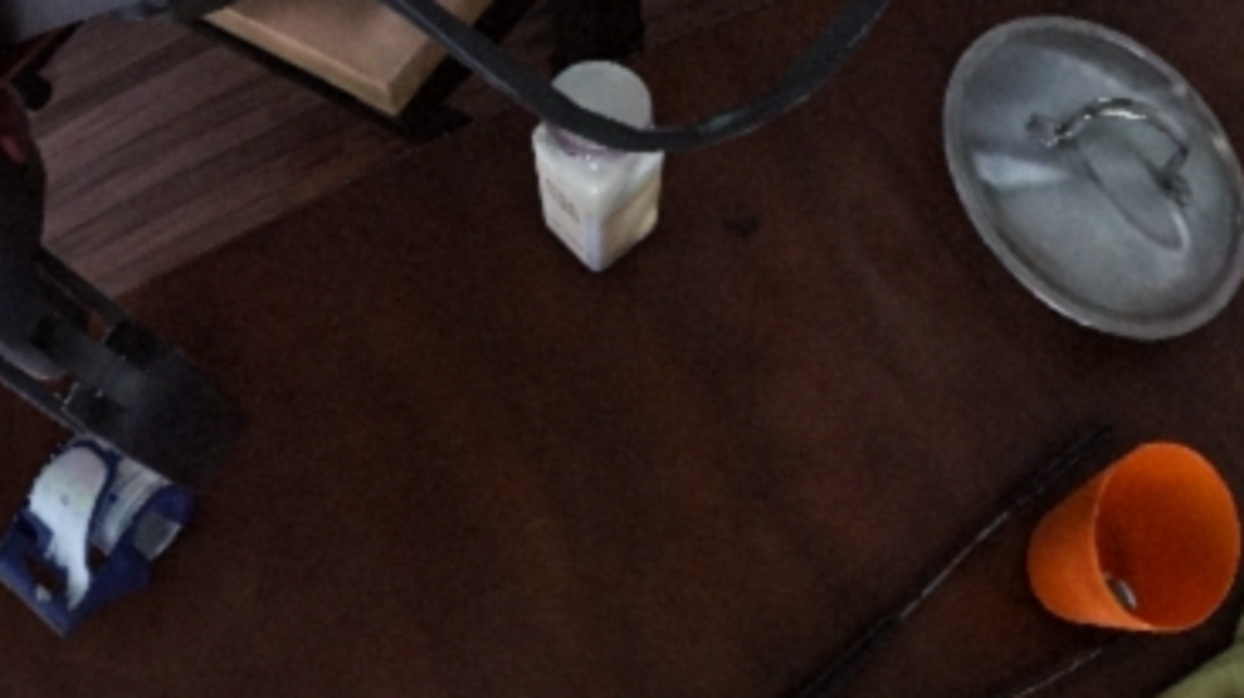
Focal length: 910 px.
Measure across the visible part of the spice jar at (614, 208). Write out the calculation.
Actual span ≈ 5.8 cm
Endpoints: (538, 191), (657, 218)
Span in pixels = √((657 - 538)² + (218 - 191)²) = 122 px
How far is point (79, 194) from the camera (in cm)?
135.9
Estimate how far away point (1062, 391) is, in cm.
41.0
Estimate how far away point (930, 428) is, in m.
0.407
